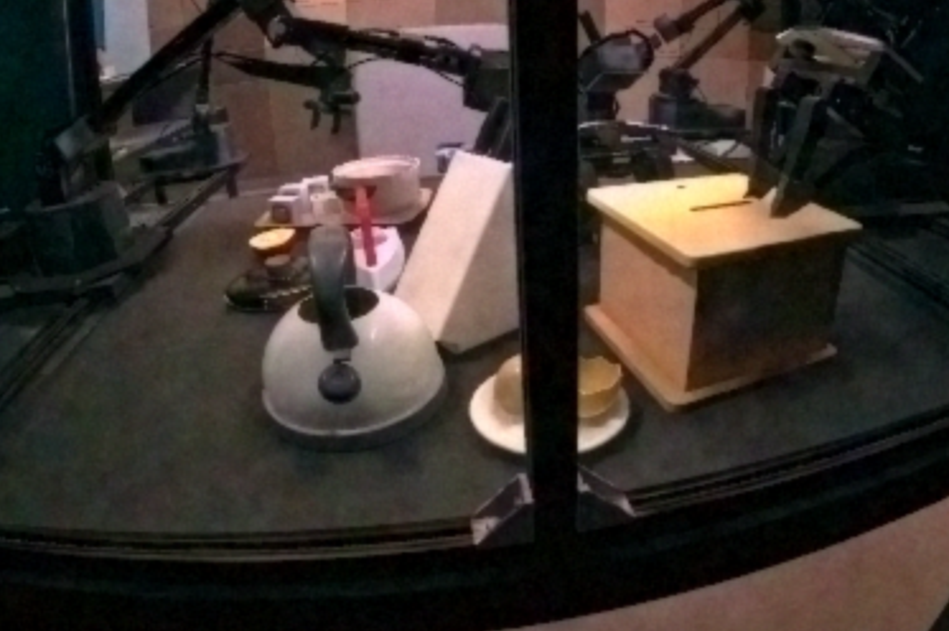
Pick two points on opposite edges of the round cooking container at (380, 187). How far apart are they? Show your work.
Actual span: about 10.9 cm
Opposite edges: (333, 187), (419, 187)
Apparent span = 419 - 333 = 86 px
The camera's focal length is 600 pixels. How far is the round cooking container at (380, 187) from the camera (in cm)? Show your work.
Distance = focal length * actual span / apparent span = 600 * 10.9 / 86 = 76.0 cm
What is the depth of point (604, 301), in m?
0.479
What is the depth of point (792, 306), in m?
0.387
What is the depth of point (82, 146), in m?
0.491
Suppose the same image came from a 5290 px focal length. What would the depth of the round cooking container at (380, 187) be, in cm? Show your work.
Distance = focal length * actual span / apparent span = 5290 * 10.9 / 86 = 670.5 cm
